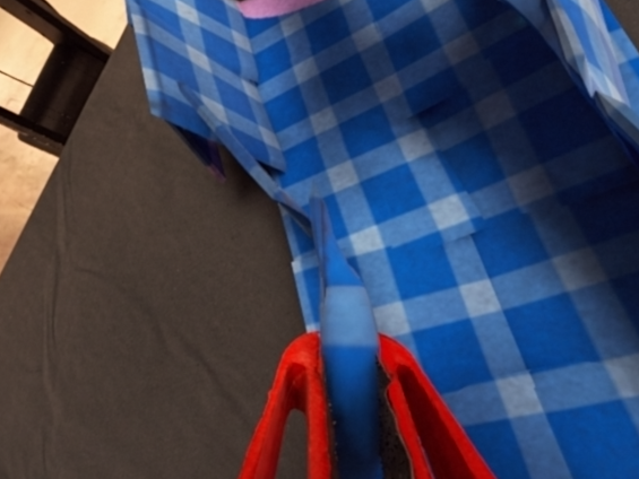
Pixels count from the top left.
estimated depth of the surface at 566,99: 0.170 metres.
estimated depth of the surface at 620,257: 0.155 metres.
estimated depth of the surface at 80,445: 0.241 metres.
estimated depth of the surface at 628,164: 0.155 metres.
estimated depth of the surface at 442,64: 0.202 metres.
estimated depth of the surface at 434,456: 0.072 metres.
